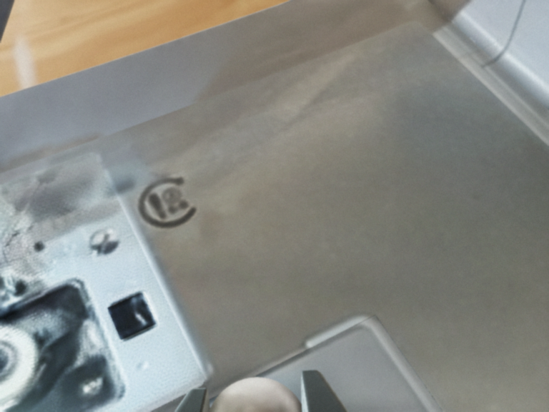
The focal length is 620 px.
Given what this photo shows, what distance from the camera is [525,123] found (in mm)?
179

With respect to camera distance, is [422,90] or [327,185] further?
[422,90]

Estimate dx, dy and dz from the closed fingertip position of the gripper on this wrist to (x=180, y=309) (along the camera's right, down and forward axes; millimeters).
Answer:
(-19, -11, 35)

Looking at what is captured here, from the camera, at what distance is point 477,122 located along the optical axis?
0.586 feet

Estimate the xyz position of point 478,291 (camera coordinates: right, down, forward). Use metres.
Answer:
(0.049, 0.020, 0.148)

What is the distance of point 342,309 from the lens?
0.145m

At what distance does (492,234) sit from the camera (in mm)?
157

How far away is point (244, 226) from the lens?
159mm

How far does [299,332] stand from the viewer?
142mm

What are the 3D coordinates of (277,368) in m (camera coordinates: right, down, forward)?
(0.001, 0.036, 0.138)

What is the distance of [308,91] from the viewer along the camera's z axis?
7.36 inches

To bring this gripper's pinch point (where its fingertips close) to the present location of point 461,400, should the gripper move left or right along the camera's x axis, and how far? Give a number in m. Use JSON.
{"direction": "right", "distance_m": 0.043}

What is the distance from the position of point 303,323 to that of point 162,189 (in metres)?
0.054

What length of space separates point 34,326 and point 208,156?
0.063 m

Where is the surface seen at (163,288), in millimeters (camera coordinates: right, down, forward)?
(-27, 20, 149)

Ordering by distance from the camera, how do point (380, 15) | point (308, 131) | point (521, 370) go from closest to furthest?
point (521, 370) → point (308, 131) → point (380, 15)

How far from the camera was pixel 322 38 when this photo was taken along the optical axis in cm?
20.1

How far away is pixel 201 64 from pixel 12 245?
0.261ft

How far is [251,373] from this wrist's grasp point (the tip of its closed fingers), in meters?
0.026

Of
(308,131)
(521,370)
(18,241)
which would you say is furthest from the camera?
(308,131)

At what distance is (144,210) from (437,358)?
0.082 metres

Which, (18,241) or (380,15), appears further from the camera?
(380,15)

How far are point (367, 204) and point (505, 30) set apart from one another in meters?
0.073

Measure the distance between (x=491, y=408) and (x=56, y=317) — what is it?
0.327 ft

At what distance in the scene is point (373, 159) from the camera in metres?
0.172
